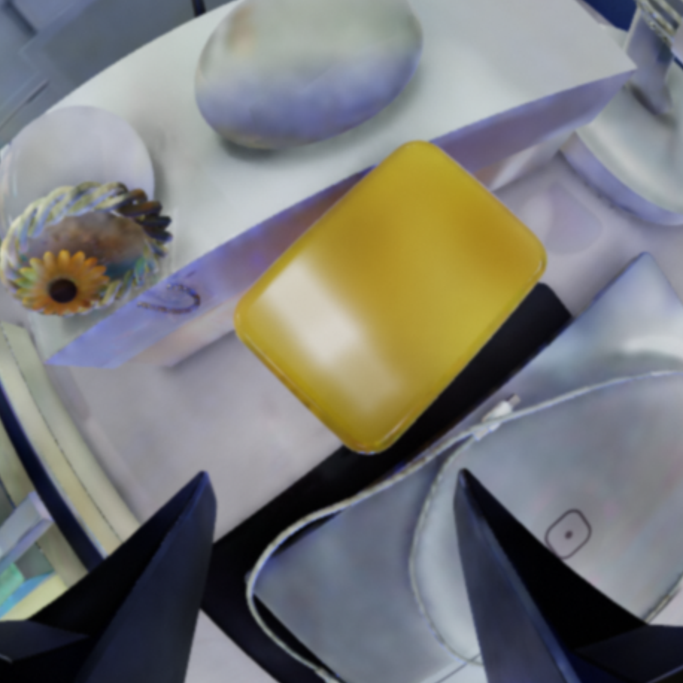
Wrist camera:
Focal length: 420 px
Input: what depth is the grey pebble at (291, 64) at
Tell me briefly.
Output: The z-distance from the camera to the grey pebble at (291, 64) is 0.101 meters.
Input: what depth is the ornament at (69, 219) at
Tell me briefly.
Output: The z-distance from the camera to the ornament at (69, 219) is 0.095 meters.
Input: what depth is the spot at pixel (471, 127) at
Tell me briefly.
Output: The z-distance from the camera to the spot at pixel (471, 127) is 0.136 meters.
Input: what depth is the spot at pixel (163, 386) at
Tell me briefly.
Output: The z-distance from the camera to the spot at pixel (163, 386) is 0.249 meters.
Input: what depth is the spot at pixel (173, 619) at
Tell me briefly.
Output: The z-distance from the camera to the spot at pixel (173, 619) is 0.074 meters.
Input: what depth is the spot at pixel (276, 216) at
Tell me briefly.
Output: The z-distance from the camera to the spot at pixel (276, 216) is 0.134 meters.
